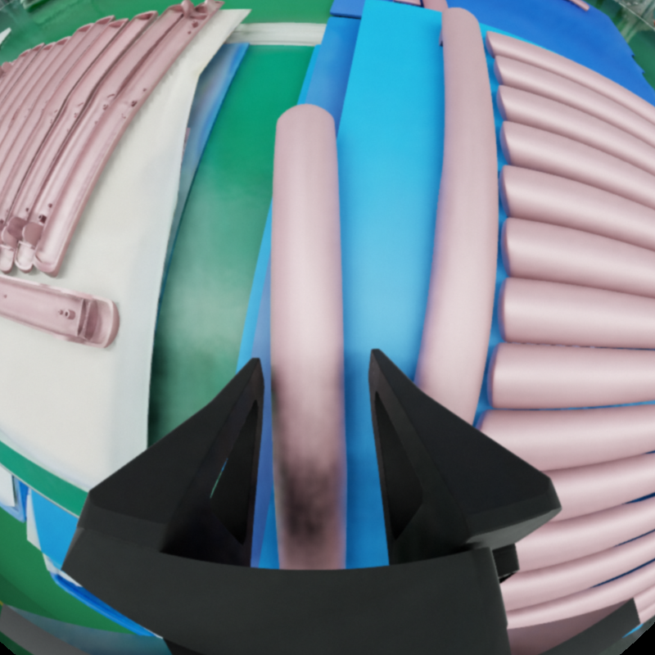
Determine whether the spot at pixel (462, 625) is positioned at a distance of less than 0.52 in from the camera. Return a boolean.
False

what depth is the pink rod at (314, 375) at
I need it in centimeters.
About 11.0 cm.

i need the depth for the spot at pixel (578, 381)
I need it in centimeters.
About 11.2 cm.

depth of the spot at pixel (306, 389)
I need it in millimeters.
About 109 mm.

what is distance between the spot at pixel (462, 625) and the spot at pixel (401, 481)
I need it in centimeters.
About 6.2 cm.

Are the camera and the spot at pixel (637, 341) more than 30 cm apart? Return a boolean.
False

